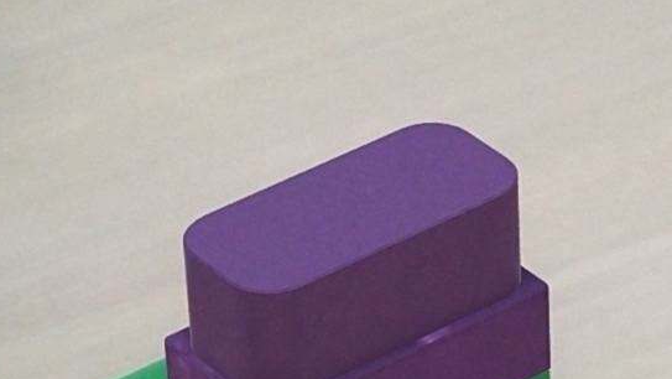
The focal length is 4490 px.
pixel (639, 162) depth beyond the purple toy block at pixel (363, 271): 16.4 centimeters
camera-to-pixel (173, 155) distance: 94.4 centimeters
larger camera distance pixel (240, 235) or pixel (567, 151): pixel (567, 151)
